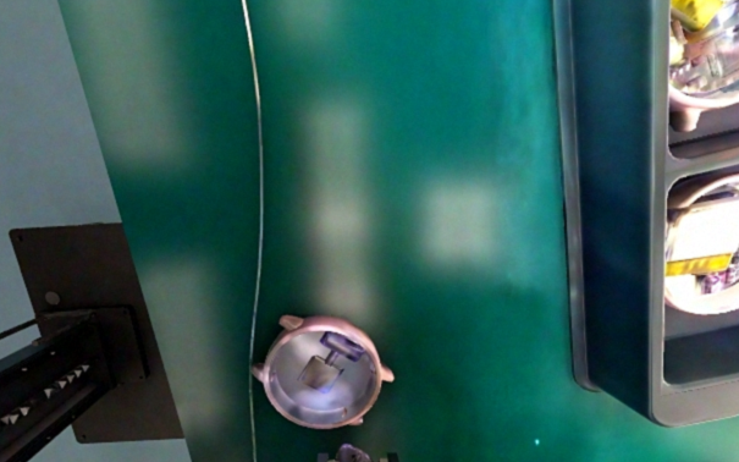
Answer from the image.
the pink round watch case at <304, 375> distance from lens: 9.6 cm
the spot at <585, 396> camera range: 11.8 cm
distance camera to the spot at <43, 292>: 46.5 cm
